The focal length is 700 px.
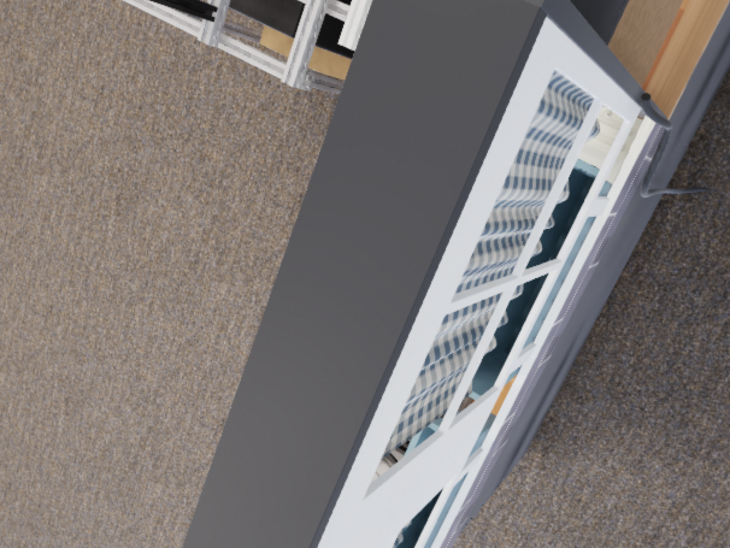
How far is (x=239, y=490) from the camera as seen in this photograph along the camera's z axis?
379mm

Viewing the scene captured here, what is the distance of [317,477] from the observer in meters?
0.35

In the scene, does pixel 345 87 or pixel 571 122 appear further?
pixel 571 122

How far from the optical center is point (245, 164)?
5.390 feet

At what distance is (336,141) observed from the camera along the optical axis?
1.076 ft

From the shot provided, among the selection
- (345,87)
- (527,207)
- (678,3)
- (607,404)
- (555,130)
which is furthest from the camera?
(607,404)

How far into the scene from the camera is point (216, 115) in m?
1.67

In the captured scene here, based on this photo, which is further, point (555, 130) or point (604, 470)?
point (604, 470)

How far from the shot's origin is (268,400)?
1.191ft

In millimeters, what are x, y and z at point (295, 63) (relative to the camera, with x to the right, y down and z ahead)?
(-84, -267, 938)

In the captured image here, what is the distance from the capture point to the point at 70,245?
1.93 metres

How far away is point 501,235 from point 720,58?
691mm

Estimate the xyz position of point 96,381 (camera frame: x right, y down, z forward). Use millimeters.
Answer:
(-702, 290, 1949)

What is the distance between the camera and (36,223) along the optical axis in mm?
1980

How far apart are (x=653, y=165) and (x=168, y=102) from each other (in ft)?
4.37

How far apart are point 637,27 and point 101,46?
150.6 cm

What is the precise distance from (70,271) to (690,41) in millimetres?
1667

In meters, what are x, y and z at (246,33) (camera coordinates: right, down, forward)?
(-0.209, -0.436, 1.360)

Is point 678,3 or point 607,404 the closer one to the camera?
point 678,3

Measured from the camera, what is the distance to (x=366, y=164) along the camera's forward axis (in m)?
0.32

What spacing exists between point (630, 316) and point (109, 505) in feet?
4.96

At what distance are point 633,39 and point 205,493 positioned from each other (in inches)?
19.81

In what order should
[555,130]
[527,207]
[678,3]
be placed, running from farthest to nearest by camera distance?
[678,3] → [527,207] → [555,130]
